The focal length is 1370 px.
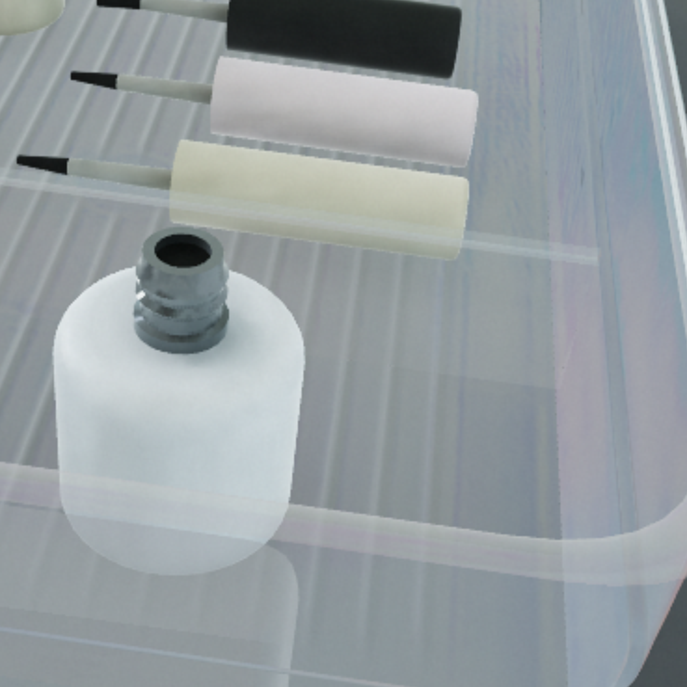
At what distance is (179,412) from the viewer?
0.584ft

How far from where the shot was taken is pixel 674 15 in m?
0.362

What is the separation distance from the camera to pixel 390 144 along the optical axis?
0.283 m

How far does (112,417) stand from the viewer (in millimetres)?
179

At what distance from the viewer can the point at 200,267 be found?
179mm

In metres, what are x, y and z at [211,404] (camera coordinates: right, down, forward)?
(-0.017, 0.008, 0.179)

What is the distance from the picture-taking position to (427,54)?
30.9 cm

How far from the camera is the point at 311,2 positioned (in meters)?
0.308

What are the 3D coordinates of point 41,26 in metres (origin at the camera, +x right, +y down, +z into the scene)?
(-0.070, -0.073, 0.317)

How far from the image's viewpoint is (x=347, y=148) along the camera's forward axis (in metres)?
0.286
